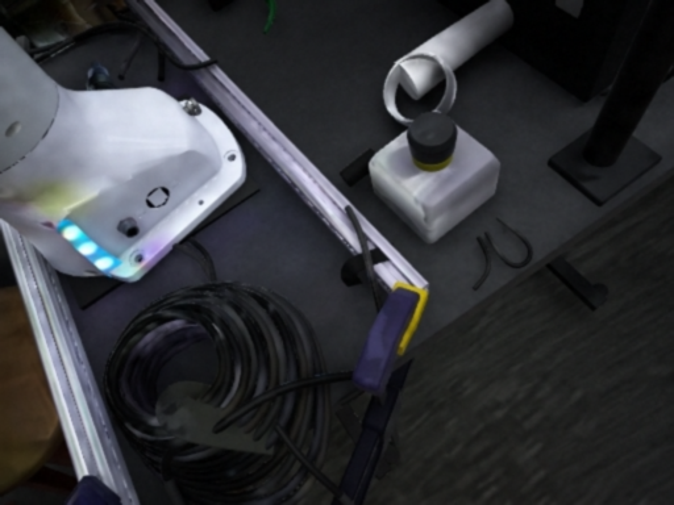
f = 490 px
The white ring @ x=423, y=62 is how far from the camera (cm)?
45.3

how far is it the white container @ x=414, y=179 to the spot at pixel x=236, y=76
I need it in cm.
27.9

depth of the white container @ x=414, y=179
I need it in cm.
38.8

